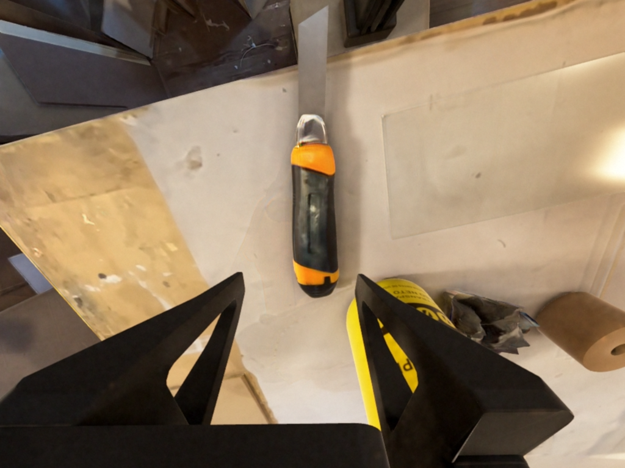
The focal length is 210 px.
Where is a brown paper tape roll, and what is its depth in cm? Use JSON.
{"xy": [572, 320], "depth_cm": 21.8}
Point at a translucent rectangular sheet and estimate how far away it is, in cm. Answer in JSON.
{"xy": [440, 166], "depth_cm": 17.6}
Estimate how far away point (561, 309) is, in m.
0.229
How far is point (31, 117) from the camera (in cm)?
58.4
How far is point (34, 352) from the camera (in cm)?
57.4
